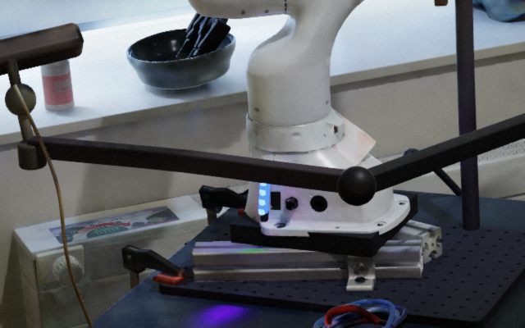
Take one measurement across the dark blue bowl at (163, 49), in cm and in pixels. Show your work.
Actual size ≈ 17.4 cm
Edge pixels: (127, 59), (230, 59)
Size in the image = 230 - 127 = 103 px
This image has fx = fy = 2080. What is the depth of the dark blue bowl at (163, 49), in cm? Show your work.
Depth = focal length × actual size / size in the image = 2080 × 17.4 / 103 = 351.4 cm
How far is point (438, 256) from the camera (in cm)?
280.1
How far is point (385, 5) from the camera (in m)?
3.937
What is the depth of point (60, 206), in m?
2.187
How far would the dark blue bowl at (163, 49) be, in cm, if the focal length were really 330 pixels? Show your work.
Depth = focal length × actual size / size in the image = 330 × 17.4 / 103 = 55.7 cm
